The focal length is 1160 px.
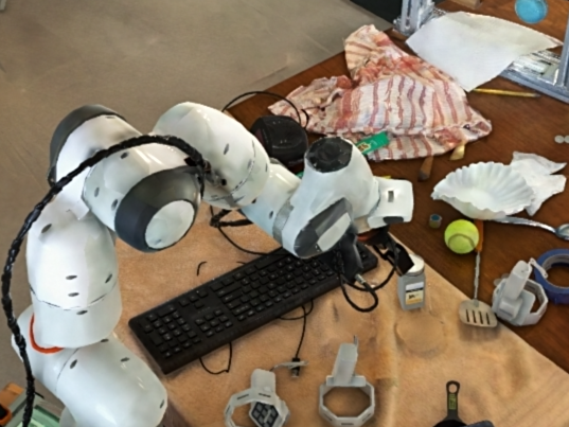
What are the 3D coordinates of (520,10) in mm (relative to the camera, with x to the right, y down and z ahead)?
(496, -427, 2417)

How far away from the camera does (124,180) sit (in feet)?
4.399

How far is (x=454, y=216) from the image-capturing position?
89.43 inches

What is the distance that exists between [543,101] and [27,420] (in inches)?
54.70

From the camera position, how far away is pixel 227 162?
144.0cm

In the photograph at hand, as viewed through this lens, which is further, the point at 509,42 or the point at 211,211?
the point at 509,42

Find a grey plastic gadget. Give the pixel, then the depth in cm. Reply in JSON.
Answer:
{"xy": [347, 368], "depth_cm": 189.0}

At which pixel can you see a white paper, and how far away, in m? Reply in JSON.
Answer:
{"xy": [476, 40], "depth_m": 2.585}

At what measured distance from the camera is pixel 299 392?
1981mm

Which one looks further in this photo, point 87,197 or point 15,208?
point 15,208

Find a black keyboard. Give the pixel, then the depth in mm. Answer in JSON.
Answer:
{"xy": [189, 327], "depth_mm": 2053}

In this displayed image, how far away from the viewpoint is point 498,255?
2199 mm

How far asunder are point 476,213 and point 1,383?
1.389 m

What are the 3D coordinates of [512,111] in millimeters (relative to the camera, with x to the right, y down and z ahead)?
(491, -219, 2487)

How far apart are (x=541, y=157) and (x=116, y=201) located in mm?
1268

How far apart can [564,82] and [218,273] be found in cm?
87.8

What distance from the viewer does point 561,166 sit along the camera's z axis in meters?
2.348

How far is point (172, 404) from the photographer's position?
1975mm

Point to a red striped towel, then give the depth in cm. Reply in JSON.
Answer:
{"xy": [392, 99], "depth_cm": 241.2}

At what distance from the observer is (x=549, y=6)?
108.32 inches

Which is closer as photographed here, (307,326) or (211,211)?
(307,326)
